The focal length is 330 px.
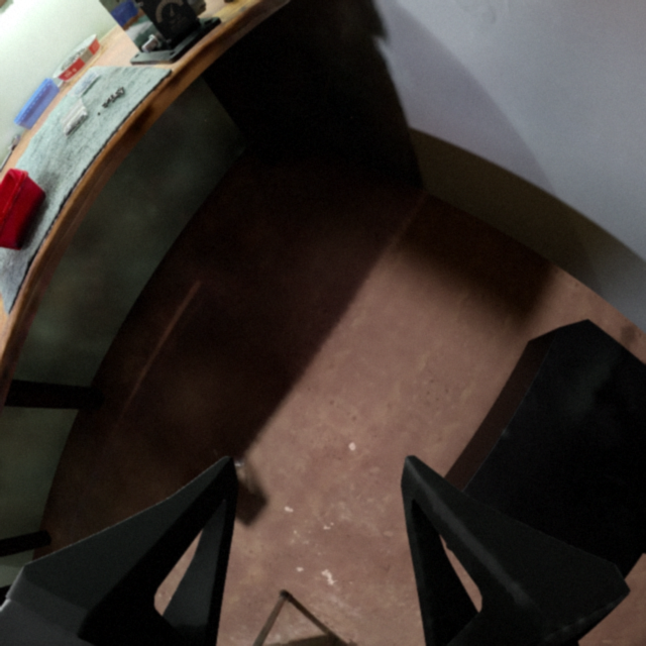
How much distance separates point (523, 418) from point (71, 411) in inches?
65.87

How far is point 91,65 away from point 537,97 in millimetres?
939

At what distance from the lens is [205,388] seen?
3.462ft

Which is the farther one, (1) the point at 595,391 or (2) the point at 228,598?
(2) the point at 228,598

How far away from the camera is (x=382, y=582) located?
2.584 feet

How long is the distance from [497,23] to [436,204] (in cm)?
66.3

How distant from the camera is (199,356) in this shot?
42.68 inches

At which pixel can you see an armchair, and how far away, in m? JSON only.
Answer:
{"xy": [262, 638], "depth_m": 0.610}

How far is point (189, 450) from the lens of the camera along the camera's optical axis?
3.368ft

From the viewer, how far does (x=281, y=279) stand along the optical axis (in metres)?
1.062

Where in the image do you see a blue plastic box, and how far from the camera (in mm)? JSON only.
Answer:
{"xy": [32, 112], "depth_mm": 456}

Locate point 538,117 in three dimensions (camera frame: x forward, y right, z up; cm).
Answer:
(46.3, 41.8, 39.8)

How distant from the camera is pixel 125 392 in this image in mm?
1145

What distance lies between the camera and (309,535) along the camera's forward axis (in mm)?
875

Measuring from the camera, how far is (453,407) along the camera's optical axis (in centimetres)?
85.5

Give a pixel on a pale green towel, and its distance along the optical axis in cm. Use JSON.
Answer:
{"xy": [41, 165], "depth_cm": 37.7}

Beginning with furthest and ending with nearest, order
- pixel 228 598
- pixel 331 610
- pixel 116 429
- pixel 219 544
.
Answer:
1. pixel 116 429
2. pixel 228 598
3. pixel 331 610
4. pixel 219 544

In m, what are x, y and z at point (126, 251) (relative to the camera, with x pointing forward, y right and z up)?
(1.050, -0.716, 0.259)

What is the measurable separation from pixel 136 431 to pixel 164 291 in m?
0.557

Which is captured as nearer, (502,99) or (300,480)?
(502,99)
